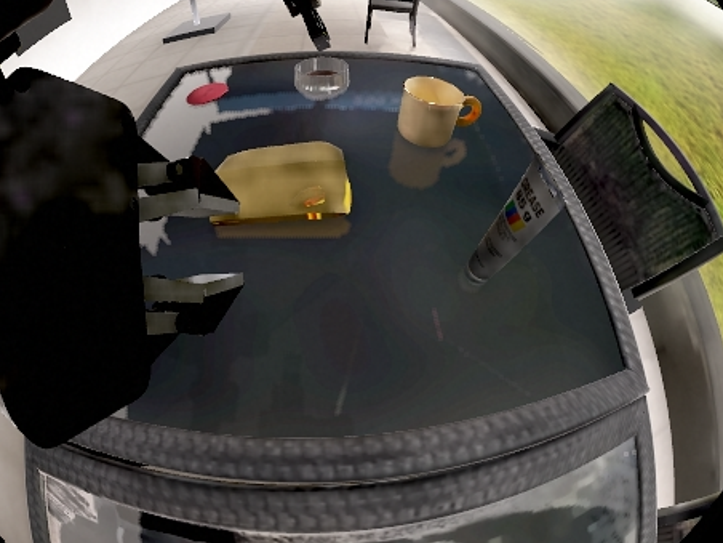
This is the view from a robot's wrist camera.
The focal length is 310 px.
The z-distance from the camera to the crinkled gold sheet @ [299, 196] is 332 mm.
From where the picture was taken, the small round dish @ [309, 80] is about 480 mm away.
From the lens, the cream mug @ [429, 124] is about 402 mm away.
